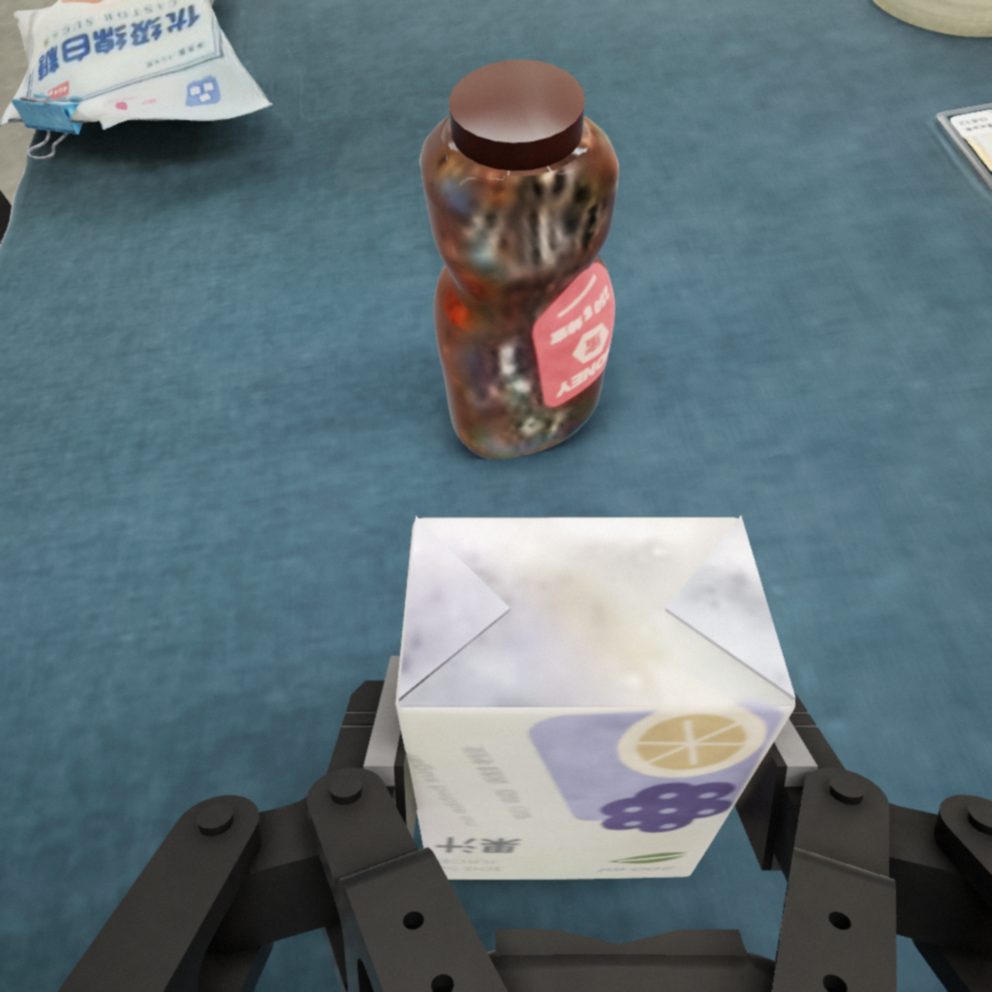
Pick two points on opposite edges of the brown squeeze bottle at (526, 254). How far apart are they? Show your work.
Physical span ≈ 13.7 cm
Edges: (509, 60), (545, 449)
Span in the image = √((545 − 509)² + (449 − 60)²) = 391 px
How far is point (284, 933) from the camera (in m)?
0.113
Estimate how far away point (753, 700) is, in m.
0.115
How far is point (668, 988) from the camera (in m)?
0.087
